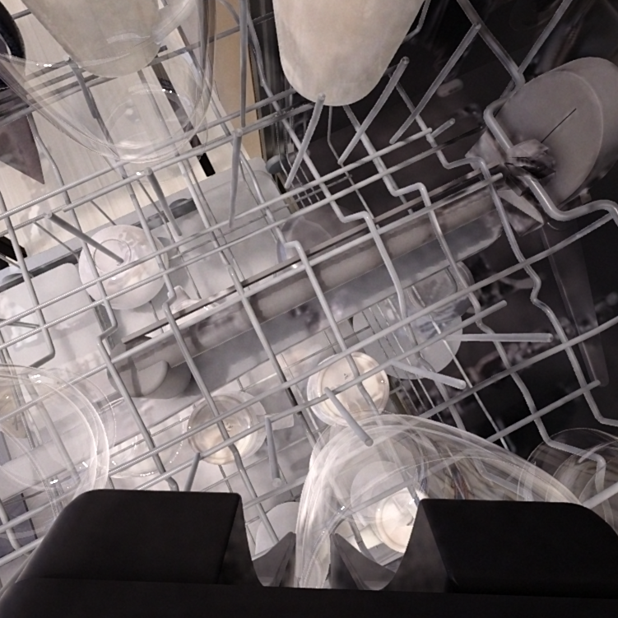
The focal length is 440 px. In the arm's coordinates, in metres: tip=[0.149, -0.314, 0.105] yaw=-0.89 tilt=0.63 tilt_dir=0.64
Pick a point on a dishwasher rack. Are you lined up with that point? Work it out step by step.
Dishwasher rack: pixel (545, 125)
Going straight down, the gripper lands at: (310, 520)
Offset right in the image ≈ 0.112 m
Offset up in the image ≈ 0.181 m
Image right, in the arm's axes = (cos(yaw), sin(yaw)) = (cos(-0.89), sin(-0.89)) = (0.629, -0.777)
Image up, in the arm's axes = (-sin(yaw), cos(yaw)) = (0.777, 0.629)
Move = offset right · image right + offset up · image up = 0.112 · (0.629, -0.777) + 0.181 · (0.777, 0.629) = (0.211, 0.027) m
Target = tip + move = (0.149, -0.314) + (0.211, 0.027) = (0.360, -0.287) m
Distance to move = √(0.211² + 0.027²) = 0.213 m
Lined up (within 0.02 m)? 0.213 ≥ 0.02, so no
